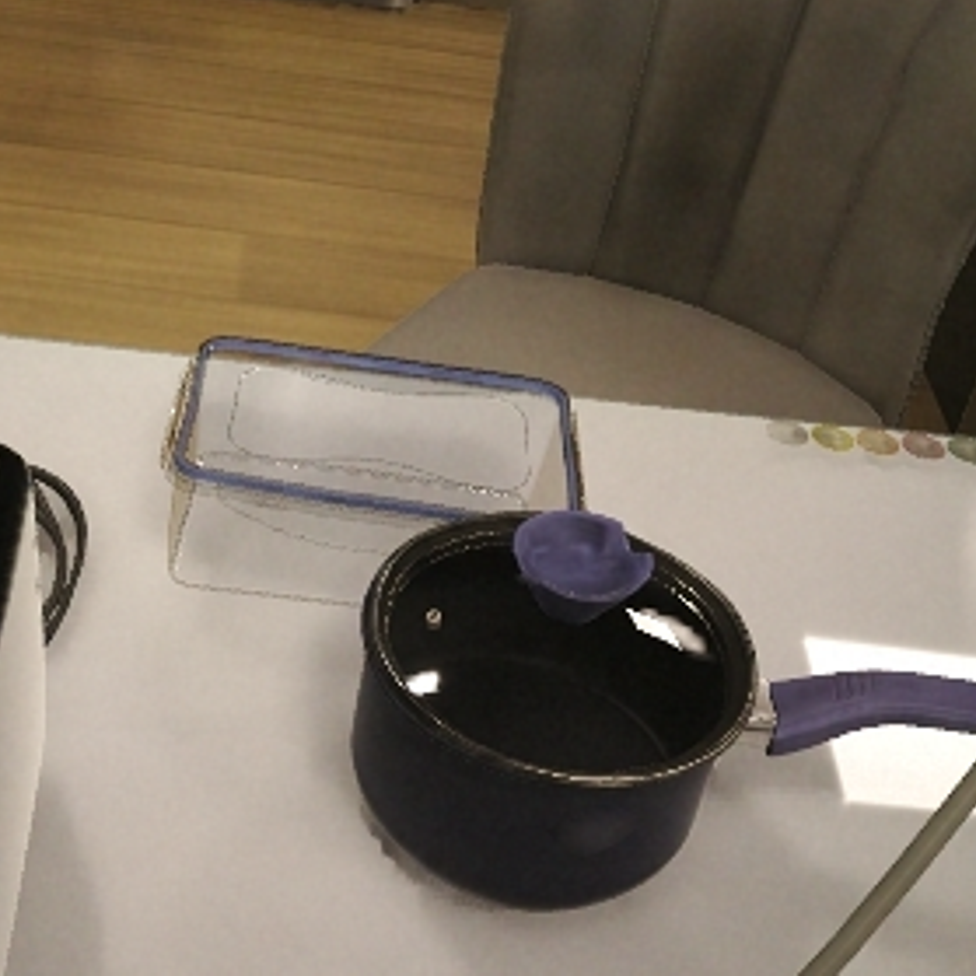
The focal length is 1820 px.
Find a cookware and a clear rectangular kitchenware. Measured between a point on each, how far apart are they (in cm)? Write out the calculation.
Cookware: at (624, 694), depth ≈ 72.9 cm
Clear rectangular kitchenware: at (372, 456), depth ≈ 88.4 cm
Difference across the image ≈ 13.3 cm
Depth difference = 88.4 - 72.9 = 15.5 cm
Distance = √(difference across the image² + depth difference²) = √(13.3² + 15.5²) = 20.4 cm
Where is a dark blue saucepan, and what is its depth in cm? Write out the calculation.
Position in the image: (467, 802)
Edges: (357, 690), (662, 867)
Span in pixels = √((662 - 357)² + (867 - 690)²) = 353 px
True span ≈ 14.7 cm
Depth = focal length × true span / span in pixels = 1820 × 14.7 / 353 = 75.8 cm
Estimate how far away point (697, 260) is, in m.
1.746
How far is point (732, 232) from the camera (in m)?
1.724
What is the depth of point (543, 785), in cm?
70.7
